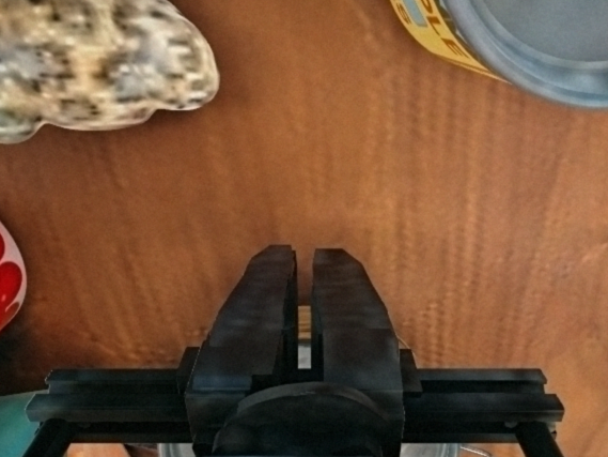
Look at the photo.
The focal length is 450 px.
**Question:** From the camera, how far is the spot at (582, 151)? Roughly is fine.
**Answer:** 0.13 metres

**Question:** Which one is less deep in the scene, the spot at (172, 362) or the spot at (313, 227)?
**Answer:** the spot at (313, 227)

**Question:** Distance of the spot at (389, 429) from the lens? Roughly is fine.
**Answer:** 0.07 metres

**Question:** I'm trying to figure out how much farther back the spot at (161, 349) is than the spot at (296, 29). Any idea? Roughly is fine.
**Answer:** 0.05 metres

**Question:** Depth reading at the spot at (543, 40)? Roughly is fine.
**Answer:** 0.08 metres

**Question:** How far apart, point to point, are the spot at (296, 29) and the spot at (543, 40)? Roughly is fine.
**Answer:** 0.07 metres

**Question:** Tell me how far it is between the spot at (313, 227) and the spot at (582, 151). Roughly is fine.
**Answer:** 0.08 metres

